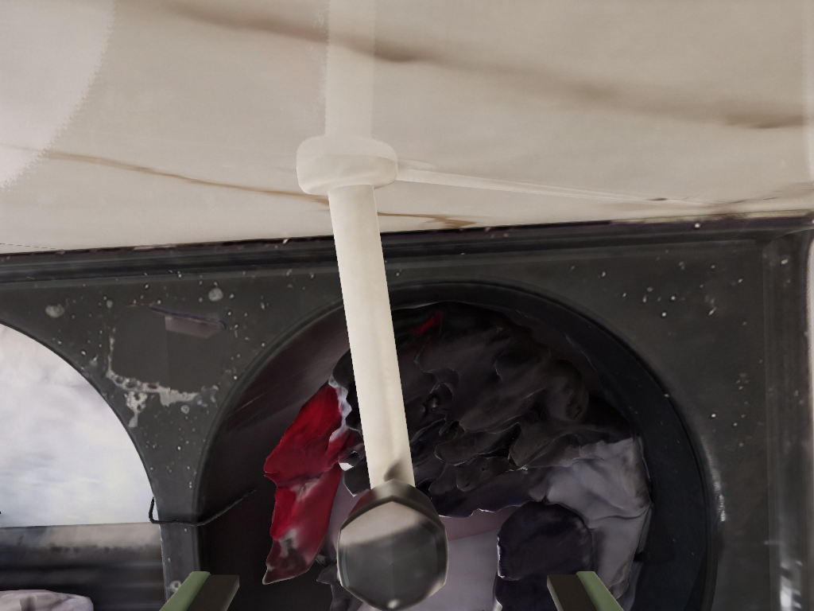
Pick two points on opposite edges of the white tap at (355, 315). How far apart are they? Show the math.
Real size: about 9.3 cm
Edges: (346, 154), (361, 422)
Apparent size = sqrt((361 - 346)^2 + (422 - 154)^2) = 268 px
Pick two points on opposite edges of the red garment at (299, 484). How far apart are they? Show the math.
Real size: about 20.5 cm
Edges: (278, 581), (321, 385)
Apparent size = sqrt((321 - 278)^2 + (581 - 385)^2) = 201 px
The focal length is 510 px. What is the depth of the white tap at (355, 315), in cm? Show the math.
Depth = focal length * real size / apparent size = 510 * 9.3 / 268 = 17.7 cm
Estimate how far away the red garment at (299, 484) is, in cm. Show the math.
Depth = focal length * real size / apparent size = 510 * 20.5 / 201 = 52.0 cm
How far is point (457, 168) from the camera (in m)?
0.191
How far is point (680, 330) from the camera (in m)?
0.437
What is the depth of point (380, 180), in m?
0.174
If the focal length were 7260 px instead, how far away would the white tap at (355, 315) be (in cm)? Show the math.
Depth = focal length * real size / apparent size = 7260 * 9.3 / 268 = 251.9 cm
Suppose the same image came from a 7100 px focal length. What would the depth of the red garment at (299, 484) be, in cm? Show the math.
Depth = focal length * real size / apparent size = 7100 * 20.5 / 201 = 724.1 cm
